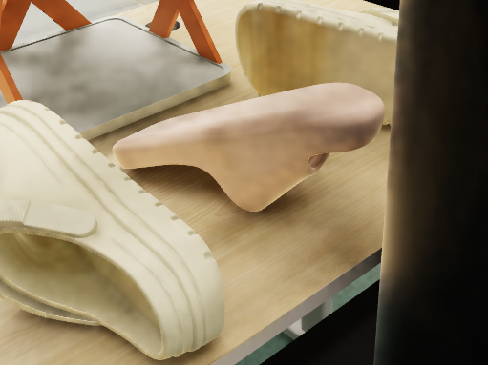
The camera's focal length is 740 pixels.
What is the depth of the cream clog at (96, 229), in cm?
52.7
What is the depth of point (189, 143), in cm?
60.6
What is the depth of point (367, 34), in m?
0.69
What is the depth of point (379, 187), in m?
0.65
